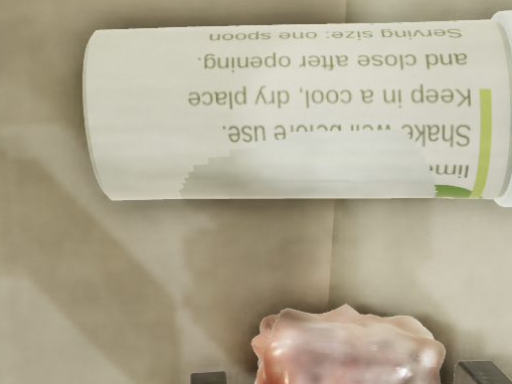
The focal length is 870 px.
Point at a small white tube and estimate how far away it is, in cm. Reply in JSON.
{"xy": [406, 137], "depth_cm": 13.3}
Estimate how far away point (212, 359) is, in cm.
17.7
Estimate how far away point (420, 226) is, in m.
0.168
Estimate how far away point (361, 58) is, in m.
0.133
